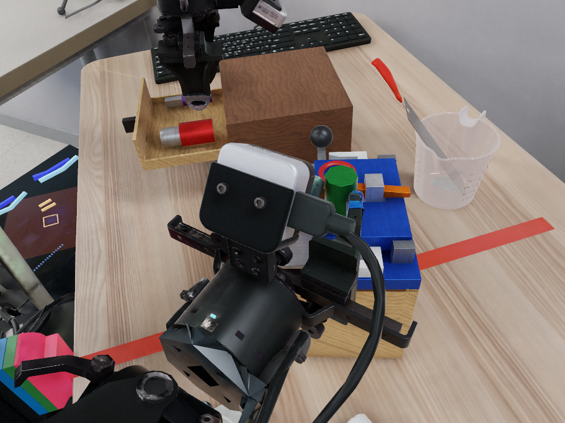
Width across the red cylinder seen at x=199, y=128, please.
Roughly 29 millimetres
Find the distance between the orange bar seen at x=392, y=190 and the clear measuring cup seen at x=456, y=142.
Roughly 244 millimetres
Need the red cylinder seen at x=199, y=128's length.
Roughly 65 millimetres
